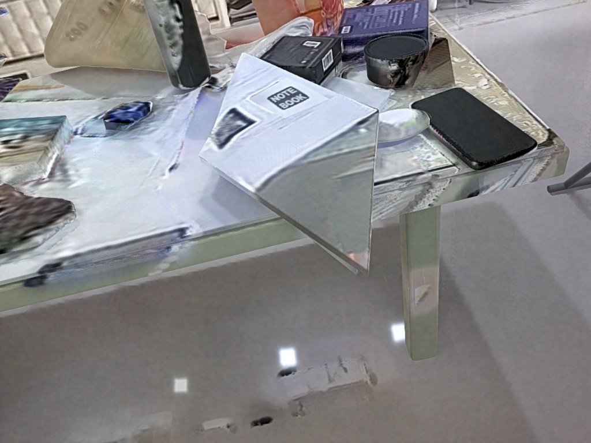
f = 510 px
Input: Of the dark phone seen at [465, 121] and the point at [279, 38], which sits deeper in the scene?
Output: the point at [279, 38]
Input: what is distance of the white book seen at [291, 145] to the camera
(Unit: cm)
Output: approx. 61 cm
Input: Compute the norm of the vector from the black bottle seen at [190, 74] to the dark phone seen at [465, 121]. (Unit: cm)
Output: approx. 45 cm
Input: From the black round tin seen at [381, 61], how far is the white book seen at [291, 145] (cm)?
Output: approx. 23 cm
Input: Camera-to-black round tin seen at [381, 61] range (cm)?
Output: approx. 74 cm
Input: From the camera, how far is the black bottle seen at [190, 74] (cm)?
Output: approx. 84 cm
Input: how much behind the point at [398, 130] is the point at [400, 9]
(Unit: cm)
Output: approx. 21 cm
